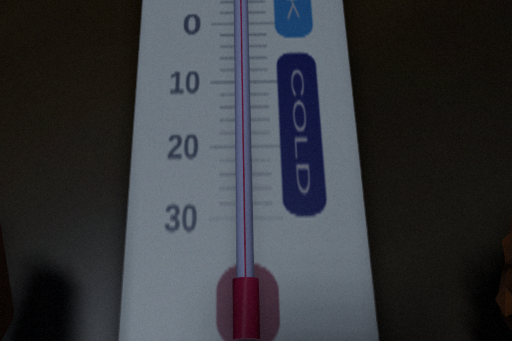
Would the gripper still be short of the surface at (309, 10) after advancing 2cm in the direction it points?

Yes.

For the hand to aim right at the surface at (309, 10), up or down according to its camera?

up

How far does the hand need to go straight ahead to be even with the surface at (307, 243) in cm? Just the number.

1.0

Given the gripper's current pointing direction, how far ahead of the fingertips is the surface at (287, 249) in cm? Just the number.

1.0

